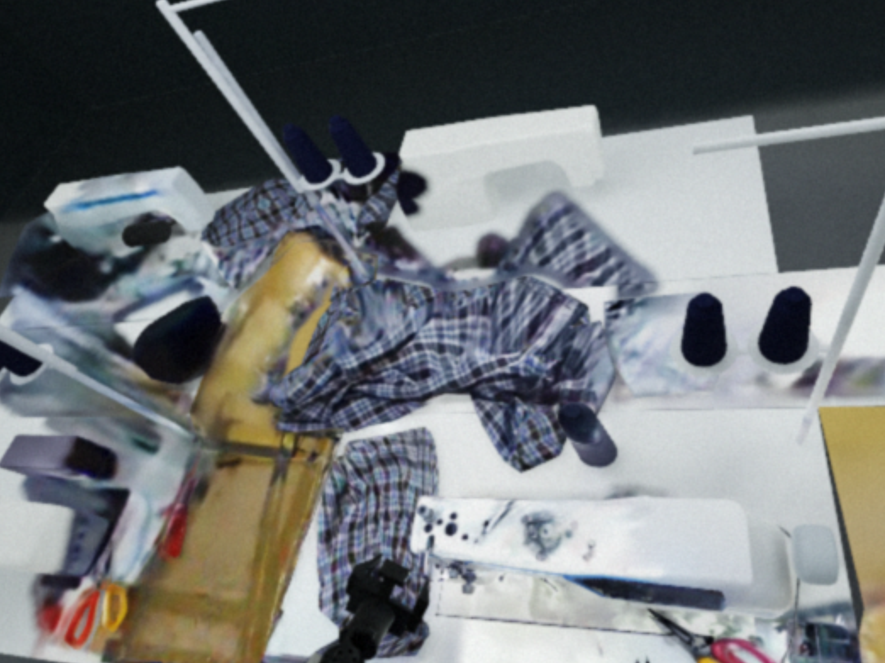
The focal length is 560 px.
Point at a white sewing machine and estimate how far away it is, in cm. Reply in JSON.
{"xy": [695, 572], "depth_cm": 74.8}
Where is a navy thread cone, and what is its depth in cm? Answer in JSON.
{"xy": [782, 328], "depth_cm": 71.9}
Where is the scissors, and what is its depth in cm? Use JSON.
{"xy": [709, 648], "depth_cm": 90.4}
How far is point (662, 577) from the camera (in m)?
0.759
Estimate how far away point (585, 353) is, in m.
1.187
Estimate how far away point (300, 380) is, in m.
1.265
